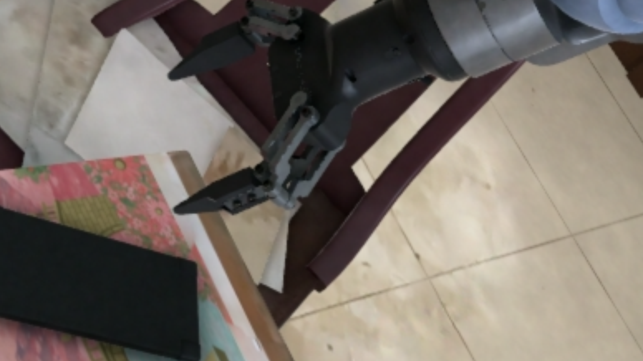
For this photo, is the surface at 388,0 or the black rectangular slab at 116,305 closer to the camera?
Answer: the surface at 388,0
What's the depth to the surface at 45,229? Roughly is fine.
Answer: 0.81 metres
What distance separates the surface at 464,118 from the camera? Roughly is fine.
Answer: 1.32 metres
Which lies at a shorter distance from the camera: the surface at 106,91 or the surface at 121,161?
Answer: the surface at 121,161
